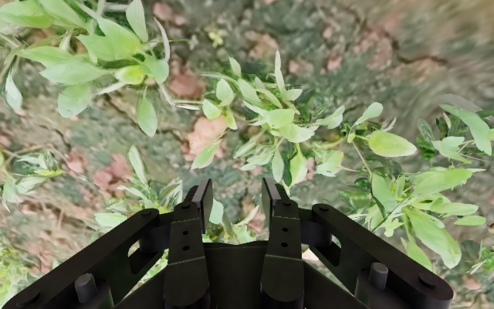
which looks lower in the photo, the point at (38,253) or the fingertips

the point at (38,253)

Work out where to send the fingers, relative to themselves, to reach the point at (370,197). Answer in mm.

122 to the right, 22 down, 30 forward

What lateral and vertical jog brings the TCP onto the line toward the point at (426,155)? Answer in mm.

151 to the right, 23 up

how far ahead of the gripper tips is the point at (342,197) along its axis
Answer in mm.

33

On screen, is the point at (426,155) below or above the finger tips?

above

